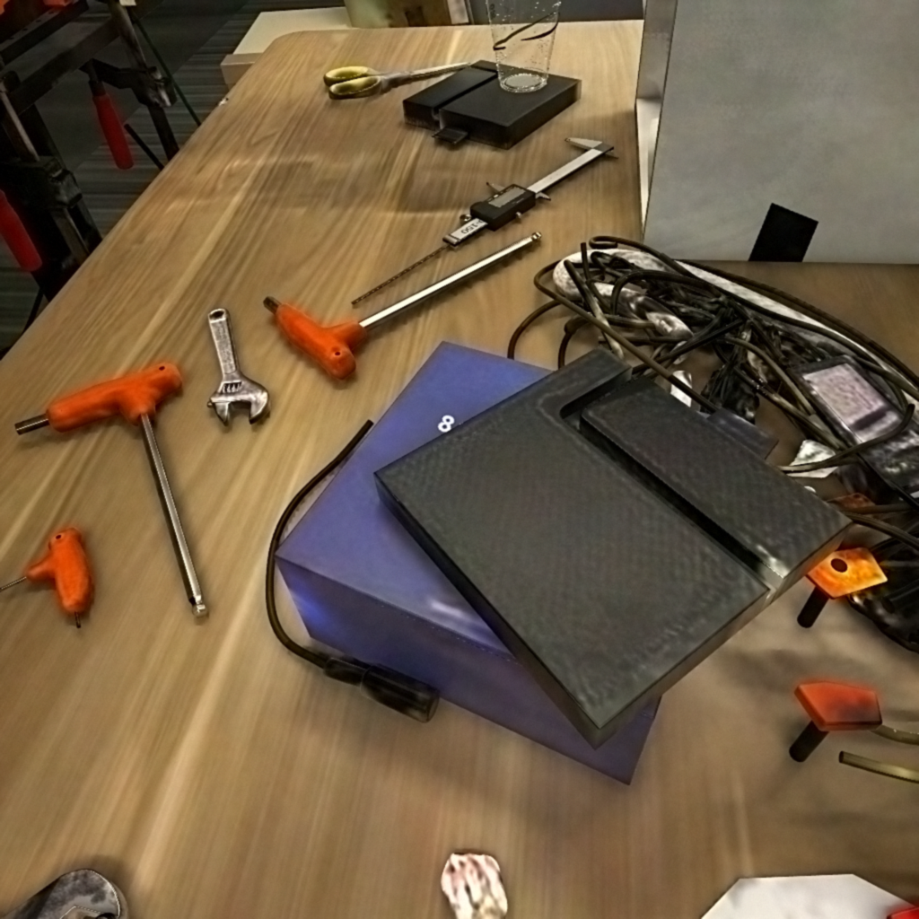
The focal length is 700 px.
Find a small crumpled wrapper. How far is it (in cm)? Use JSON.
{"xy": [460, 887], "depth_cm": 29.6}
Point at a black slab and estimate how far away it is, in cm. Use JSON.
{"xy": [585, 591], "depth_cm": 28.0}
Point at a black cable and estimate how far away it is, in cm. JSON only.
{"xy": [394, 692], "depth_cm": 34.6}
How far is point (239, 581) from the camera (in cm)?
41.6
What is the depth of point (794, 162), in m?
0.530
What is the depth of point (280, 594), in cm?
40.8
